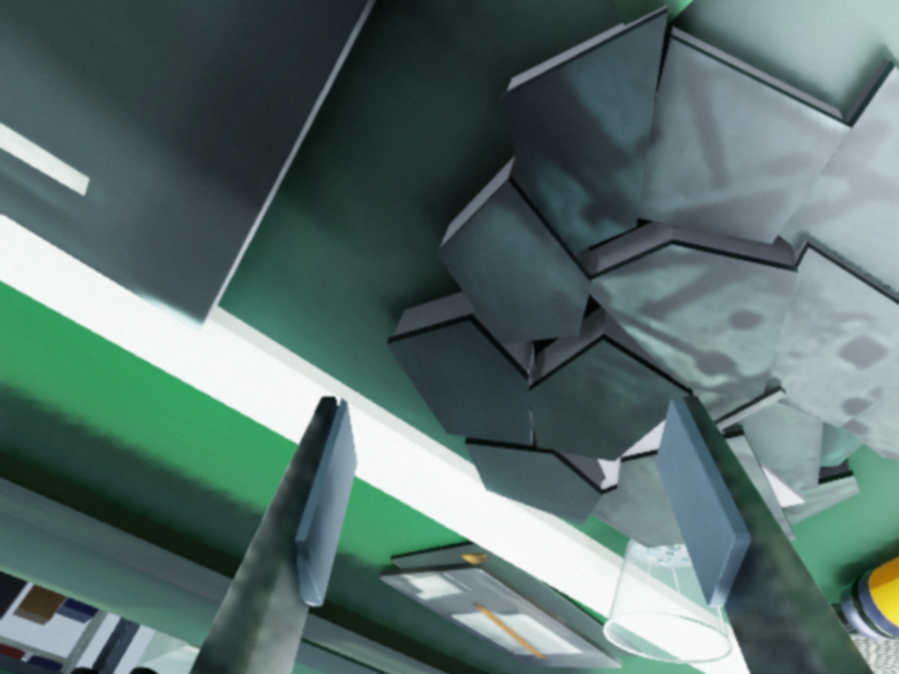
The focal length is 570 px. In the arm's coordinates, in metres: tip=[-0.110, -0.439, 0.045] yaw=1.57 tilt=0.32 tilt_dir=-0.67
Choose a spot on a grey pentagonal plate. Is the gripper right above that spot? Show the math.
Grey pentagonal plate: pixel (720, 134)
Going straight down, the gripper lands at: (537, 297)
Gap right in the image ≈ 0.039 m
Gap up in the image ≈ 0.053 m
Image right, in the arm's axes = (cos(yaw), sin(yaw)) = (cos(1.57), sin(1.57)) = (0.001, 1.000)
Image up, in the arm's axes = (-sin(yaw), cos(yaw)) = (-1.000, 0.001)
Move = gap right × image right + gap up × image up = 0.039 × (0.001, 1.000) + 0.053 × (-1.000, 0.001) = (-0.053, 0.039) m
New position = tip + move = (-0.110, -0.439) + (-0.053, 0.039) = (-0.163, -0.400) m
Distance to move = √((-0.053)² + 0.039²) = 0.066 m
Lined up (within 0.02 m)? 0.066 ≥ 0.02, so no
